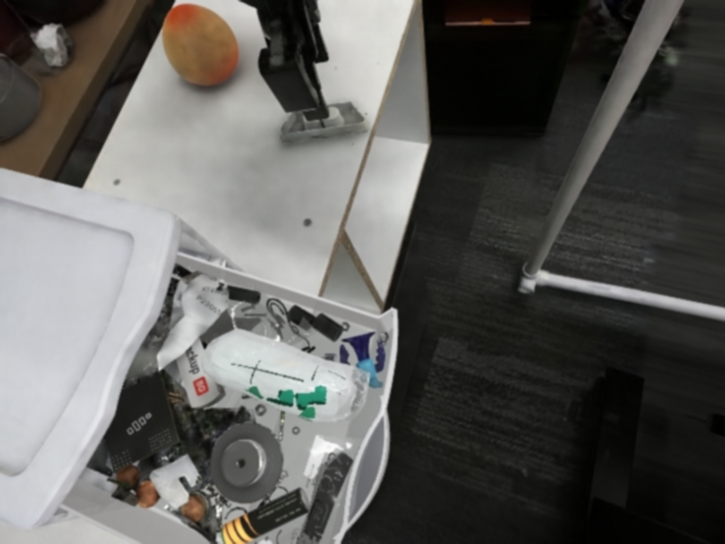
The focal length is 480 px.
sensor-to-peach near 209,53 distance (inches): 19.2
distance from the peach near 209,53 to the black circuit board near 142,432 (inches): 14.9
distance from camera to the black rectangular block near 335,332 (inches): 11.6
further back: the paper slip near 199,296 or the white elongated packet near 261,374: paper slip
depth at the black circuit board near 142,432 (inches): 11.1
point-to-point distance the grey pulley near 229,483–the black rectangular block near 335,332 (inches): 4.2
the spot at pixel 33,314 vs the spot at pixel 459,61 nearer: spot at pixel 33,314
